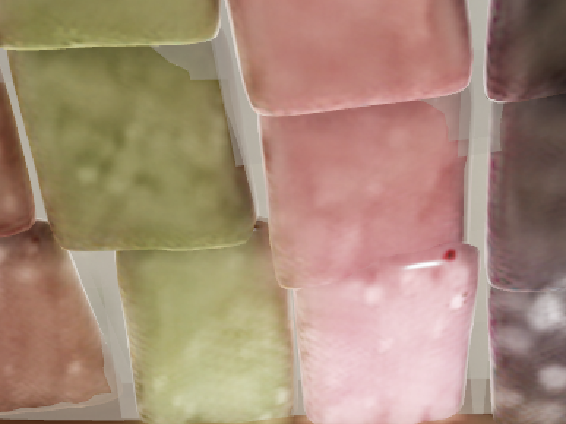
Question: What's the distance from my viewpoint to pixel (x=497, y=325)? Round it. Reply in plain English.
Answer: Pixel (x=497, y=325) sits about 24 cm away.

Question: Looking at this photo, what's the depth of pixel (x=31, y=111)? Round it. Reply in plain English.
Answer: 22 cm, roughly.

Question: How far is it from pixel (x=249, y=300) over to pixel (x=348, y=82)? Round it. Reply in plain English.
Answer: My estimate is 6 cm.

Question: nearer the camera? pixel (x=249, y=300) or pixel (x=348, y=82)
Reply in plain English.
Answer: The closer one is pixel (x=348, y=82).

